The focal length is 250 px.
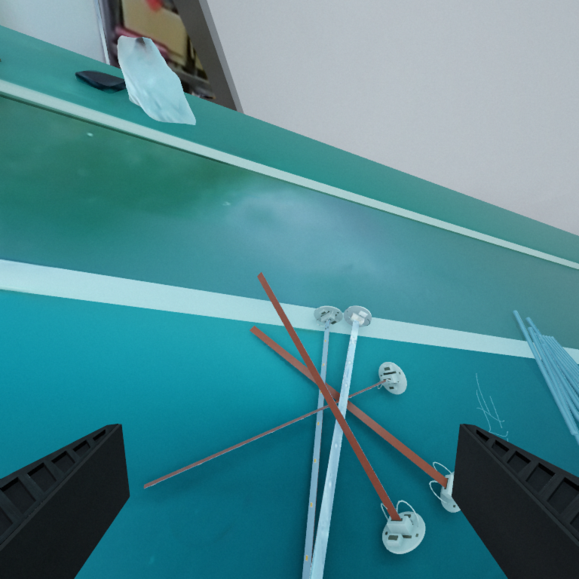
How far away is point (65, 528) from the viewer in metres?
0.061

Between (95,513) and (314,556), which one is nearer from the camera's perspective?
(95,513)

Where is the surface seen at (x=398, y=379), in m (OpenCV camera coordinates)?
(0.141, 0.116, 0.325)

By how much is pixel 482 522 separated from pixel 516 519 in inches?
0.59

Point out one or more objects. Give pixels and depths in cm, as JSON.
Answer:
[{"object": "led strip", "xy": [410, 534], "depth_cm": 22.3}, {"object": "flat black slab", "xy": [108, 82], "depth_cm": 61.7}]

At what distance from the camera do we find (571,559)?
49mm

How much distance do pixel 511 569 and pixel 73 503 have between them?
110 mm

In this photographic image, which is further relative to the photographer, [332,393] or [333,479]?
[332,393]

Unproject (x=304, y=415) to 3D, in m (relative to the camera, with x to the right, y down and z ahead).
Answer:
(0.016, 0.132, 0.263)

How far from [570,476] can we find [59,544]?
4.89 inches

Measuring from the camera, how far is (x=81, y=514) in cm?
6.5

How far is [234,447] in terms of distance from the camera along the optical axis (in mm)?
221

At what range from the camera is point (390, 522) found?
236 mm

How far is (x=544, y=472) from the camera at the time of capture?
0.213ft

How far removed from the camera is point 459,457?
0.265ft

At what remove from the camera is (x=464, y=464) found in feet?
0.257

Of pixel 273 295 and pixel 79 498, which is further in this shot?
pixel 273 295
